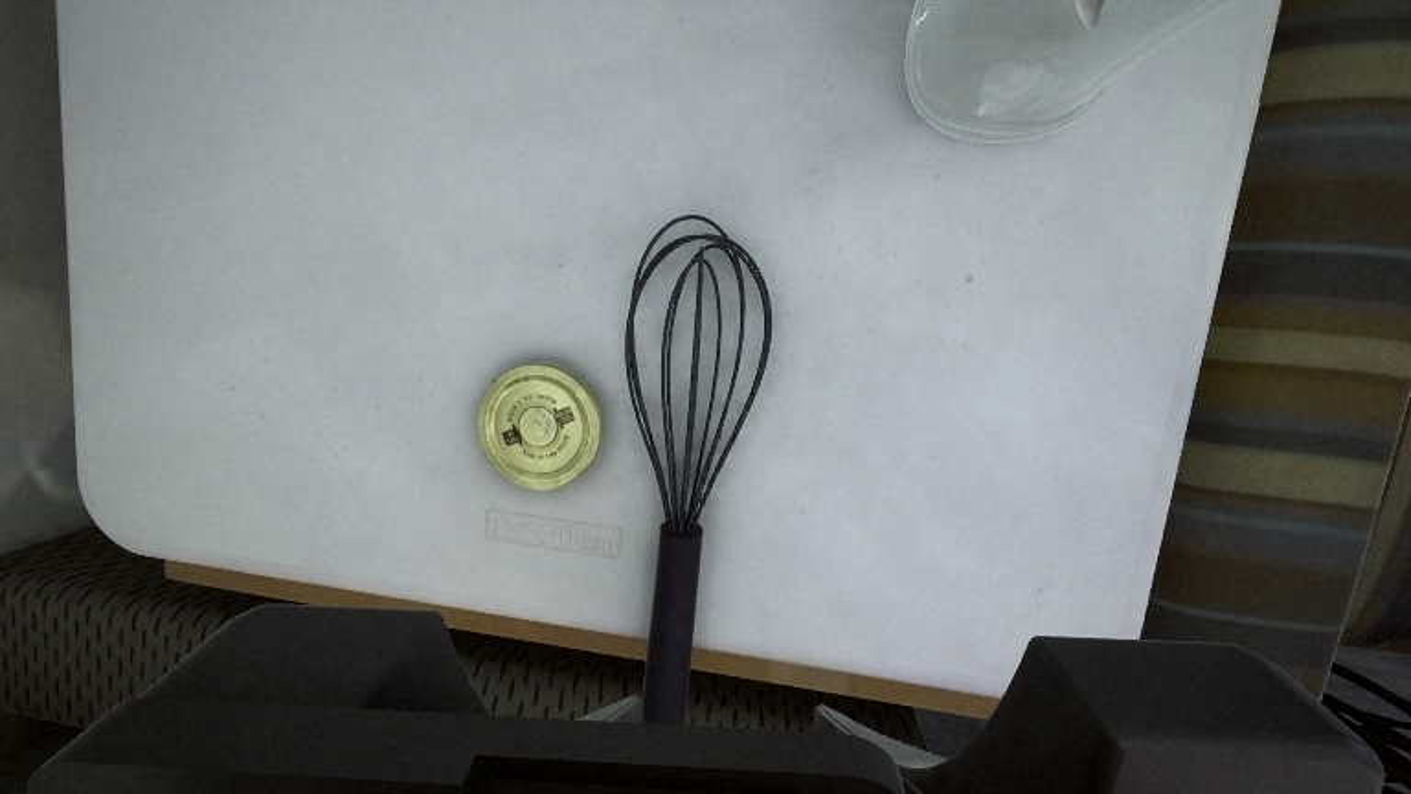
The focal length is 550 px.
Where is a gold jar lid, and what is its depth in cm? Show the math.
Pixel: (552, 423)
Opposite edges: (477, 426), (605, 426)
Span in the image = 605 - 477 = 128 px
Physical span ≈ 6.7 cm
Depth = focal length · physical span / span in the image = 550 · 6.7 / 128 = 28.8 cm
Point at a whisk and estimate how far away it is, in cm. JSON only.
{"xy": [673, 662], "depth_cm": 27.2}
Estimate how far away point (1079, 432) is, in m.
0.26
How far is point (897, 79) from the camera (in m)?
0.25
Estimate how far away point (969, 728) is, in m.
0.98
